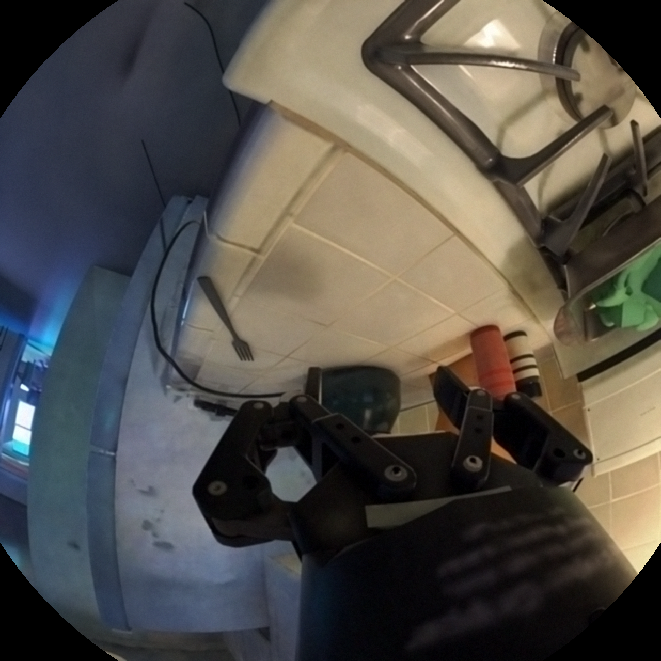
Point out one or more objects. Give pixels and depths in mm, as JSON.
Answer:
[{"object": "dark baking pan", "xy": [616, 248], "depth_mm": 128}, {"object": "burner grate", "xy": [562, 226], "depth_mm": 155}, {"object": "fork", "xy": [213, 292], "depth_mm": 240}]

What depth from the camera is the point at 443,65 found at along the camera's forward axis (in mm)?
89

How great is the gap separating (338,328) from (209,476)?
25.7 centimetres

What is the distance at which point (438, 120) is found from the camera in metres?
0.111

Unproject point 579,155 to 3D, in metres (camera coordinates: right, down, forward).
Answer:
(0.205, -0.144, 0.120)

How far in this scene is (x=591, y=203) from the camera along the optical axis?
119 mm

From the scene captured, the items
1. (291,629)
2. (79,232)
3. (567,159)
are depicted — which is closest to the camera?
(567,159)

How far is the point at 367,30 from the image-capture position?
7.0 cm

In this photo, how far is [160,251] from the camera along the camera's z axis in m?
0.829

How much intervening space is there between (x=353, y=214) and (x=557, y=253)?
7.16 inches

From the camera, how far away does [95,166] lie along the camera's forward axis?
0.770 meters

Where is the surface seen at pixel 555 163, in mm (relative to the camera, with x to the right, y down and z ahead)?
(182, -135, 134)

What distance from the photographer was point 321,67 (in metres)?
0.089

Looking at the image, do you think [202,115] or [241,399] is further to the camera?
[202,115]

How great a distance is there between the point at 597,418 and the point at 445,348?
0.938 feet

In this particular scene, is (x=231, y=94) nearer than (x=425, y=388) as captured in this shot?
No

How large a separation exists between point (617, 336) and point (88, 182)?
1942mm

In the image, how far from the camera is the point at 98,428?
50.4 centimetres
